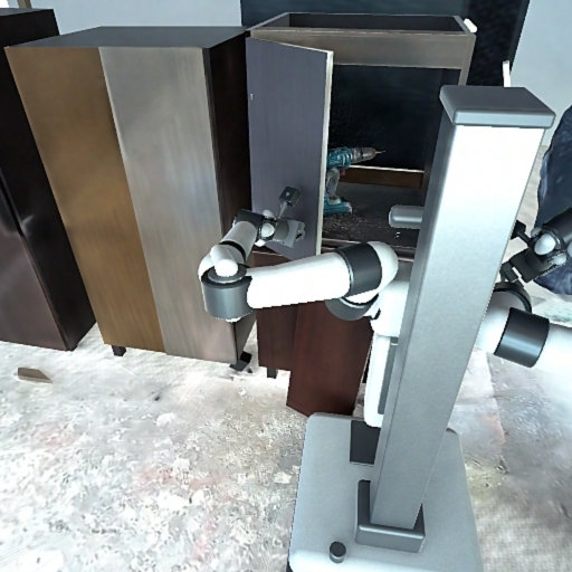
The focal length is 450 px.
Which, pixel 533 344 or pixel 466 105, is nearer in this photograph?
pixel 466 105

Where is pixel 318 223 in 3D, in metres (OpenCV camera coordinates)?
(0.086, -0.162, 1.171)

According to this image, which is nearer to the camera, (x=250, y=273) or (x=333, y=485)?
(x=250, y=273)

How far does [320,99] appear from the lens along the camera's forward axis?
39.21 inches

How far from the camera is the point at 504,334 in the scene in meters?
0.723

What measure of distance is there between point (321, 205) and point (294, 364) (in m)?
0.663

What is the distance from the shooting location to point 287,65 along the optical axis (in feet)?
3.358

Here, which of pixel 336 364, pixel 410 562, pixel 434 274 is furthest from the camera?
pixel 336 364

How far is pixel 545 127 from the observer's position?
0.504 metres

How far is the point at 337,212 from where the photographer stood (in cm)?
148.5

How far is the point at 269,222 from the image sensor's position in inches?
40.17

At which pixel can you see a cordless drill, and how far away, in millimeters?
(339, 161), 1391 millimeters

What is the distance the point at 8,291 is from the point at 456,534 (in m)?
1.716

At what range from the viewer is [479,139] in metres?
0.524

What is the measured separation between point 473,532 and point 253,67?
1287 millimetres

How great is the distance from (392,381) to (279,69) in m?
0.745

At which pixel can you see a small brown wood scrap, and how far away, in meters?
(24, 375), 1.798 meters

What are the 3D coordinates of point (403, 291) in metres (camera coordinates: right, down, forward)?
(0.222, 0.009, 0.846)

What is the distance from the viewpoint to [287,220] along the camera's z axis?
1128mm
